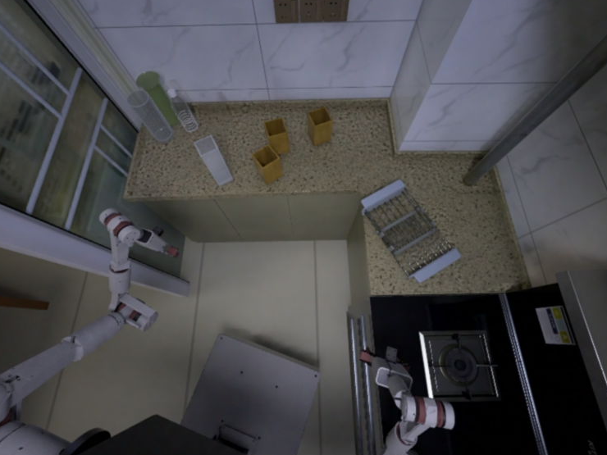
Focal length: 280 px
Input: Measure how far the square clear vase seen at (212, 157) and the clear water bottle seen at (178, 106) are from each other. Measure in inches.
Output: Around 13.9in, point to point.
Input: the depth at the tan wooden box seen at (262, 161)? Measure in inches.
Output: Maybe 49.1in.
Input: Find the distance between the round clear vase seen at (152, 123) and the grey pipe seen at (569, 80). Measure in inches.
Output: The distance is about 57.1in.
